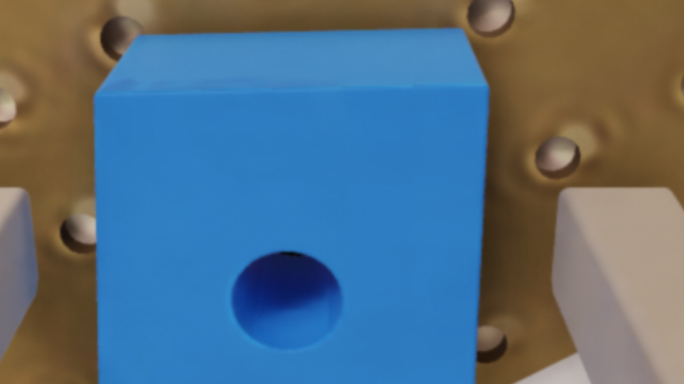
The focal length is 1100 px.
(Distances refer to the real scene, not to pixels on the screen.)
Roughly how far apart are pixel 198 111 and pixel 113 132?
12 mm

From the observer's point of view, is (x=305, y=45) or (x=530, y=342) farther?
(x=530, y=342)

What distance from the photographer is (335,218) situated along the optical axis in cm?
14.8

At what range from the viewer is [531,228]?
0.604ft

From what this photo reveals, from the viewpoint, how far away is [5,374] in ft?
0.638

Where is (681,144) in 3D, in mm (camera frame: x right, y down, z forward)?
(55, -8, 179)

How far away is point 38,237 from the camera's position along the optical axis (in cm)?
18.5

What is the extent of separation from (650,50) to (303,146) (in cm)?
6.3

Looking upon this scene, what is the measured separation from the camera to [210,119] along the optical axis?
0.142 metres

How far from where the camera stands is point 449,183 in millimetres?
146

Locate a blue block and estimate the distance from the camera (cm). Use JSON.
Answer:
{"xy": [305, 125], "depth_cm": 14.3}

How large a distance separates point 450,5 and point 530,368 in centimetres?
6.6

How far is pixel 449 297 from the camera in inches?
5.98

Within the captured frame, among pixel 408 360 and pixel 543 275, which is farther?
pixel 543 275

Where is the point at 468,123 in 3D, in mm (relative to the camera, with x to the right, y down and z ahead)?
(16, -9, 143)

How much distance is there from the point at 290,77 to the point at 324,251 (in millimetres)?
24

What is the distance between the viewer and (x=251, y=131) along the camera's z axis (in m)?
0.143

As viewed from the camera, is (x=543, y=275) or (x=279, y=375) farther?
(x=543, y=275)
